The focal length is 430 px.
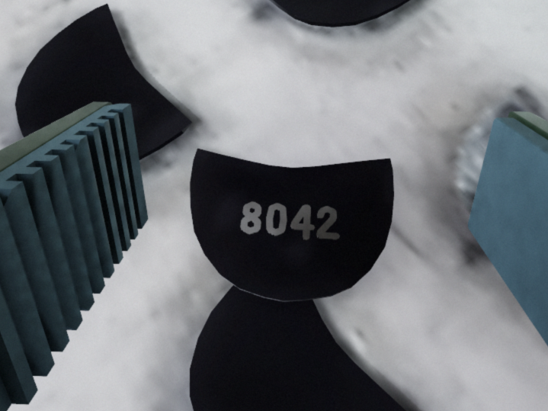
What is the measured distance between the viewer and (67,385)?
0.10 metres

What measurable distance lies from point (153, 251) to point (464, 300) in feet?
0.26

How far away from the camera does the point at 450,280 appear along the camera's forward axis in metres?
0.11

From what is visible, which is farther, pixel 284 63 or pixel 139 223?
pixel 284 63

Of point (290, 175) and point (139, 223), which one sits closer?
point (139, 223)

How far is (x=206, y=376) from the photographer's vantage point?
9.8 cm

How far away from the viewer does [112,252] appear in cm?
7.4

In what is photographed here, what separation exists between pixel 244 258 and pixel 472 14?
0.10 metres

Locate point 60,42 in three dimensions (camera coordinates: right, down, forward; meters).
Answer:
(-0.064, -0.049, 0.130)

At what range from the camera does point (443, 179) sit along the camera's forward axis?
11.5 centimetres

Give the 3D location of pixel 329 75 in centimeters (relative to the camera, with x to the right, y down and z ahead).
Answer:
(1.6, -3.8, 12.7)

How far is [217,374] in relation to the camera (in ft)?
0.32

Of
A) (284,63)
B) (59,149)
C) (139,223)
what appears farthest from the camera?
(284,63)

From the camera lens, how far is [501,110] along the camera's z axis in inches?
4.76

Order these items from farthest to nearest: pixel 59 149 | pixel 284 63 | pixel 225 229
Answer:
pixel 284 63 → pixel 225 229 → pixel 59 149

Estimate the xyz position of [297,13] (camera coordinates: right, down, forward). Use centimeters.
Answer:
(0.7, -5.9, 13.1)

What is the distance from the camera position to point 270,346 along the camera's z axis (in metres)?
0.10

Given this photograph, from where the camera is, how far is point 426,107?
0.401 ft

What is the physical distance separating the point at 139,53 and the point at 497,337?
0.13 meters

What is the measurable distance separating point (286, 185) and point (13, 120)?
0.268ft

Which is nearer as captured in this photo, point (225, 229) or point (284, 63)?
point (225, 229)

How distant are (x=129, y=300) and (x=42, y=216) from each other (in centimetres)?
5.9
